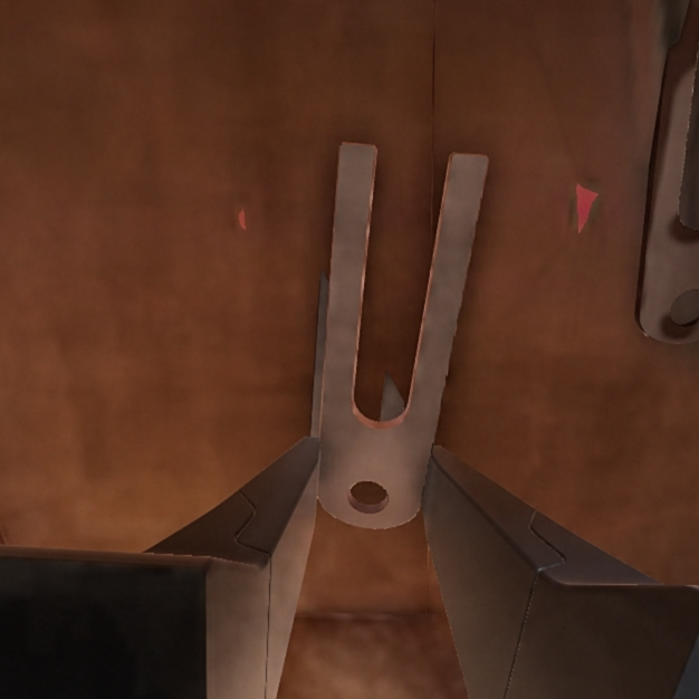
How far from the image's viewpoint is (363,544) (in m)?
0.147

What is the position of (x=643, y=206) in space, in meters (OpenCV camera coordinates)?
(0.070, -0.034, 0.105)

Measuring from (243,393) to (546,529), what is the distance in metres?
0.084

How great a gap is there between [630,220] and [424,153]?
0.175 ft

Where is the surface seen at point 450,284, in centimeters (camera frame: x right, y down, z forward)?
(1.9, -1.3, 8.5)

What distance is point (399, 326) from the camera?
0.114m

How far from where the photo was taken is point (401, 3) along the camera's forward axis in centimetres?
8.6

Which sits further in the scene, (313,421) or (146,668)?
(313,421)

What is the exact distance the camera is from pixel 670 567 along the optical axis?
15.0 cm

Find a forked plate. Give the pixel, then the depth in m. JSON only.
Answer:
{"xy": [351, 458], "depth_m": 0.102}

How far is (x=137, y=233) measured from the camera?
0.351ft

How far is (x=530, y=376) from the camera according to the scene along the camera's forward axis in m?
0.121

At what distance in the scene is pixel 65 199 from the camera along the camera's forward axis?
103 millimetres

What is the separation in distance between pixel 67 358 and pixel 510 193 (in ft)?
0.400

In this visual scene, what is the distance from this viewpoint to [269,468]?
0.275 ft

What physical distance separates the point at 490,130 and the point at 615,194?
0.116 ft

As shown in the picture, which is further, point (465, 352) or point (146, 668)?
point (465, 352)

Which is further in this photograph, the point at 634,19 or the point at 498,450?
the point at 498,450
